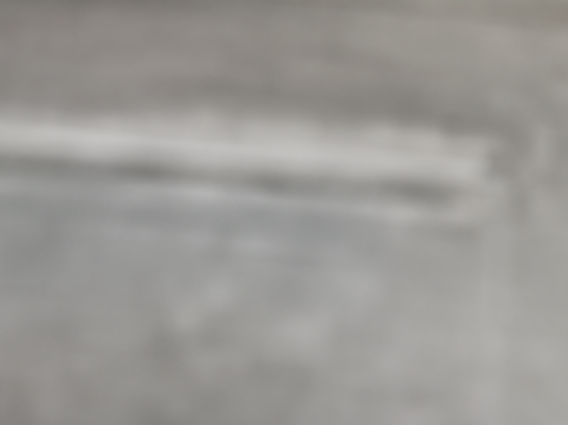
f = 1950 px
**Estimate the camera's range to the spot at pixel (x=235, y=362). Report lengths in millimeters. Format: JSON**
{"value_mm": 198}

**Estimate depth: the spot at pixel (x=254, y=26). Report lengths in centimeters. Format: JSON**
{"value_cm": 20}

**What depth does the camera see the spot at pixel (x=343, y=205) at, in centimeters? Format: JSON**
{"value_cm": 20}

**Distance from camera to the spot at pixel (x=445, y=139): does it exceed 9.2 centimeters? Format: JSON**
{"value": true}

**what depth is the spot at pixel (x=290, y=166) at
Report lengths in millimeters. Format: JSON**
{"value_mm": 202}

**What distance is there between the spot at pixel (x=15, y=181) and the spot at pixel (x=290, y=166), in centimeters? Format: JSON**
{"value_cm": 3}

